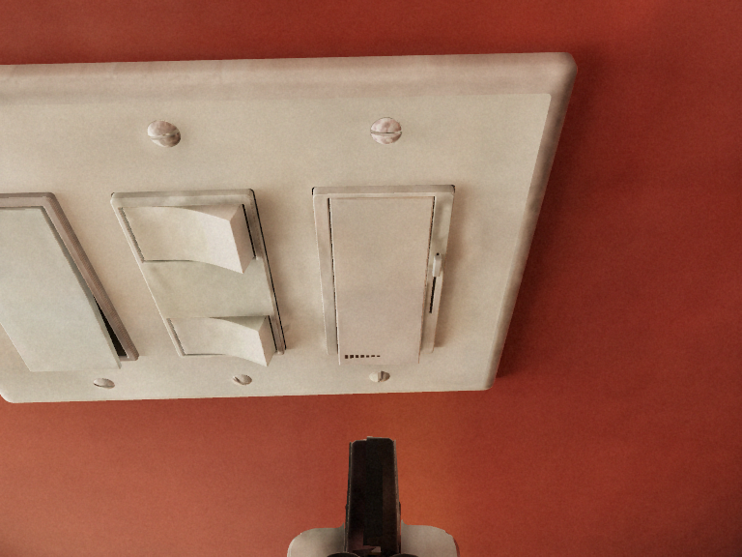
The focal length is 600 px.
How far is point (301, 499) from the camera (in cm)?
29.3
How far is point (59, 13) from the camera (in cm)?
11.4
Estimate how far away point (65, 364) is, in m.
0.178
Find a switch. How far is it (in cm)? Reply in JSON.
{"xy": [175, 227], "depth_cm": 14.4}
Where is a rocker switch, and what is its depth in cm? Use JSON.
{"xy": [47, 271], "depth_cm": 15.3}
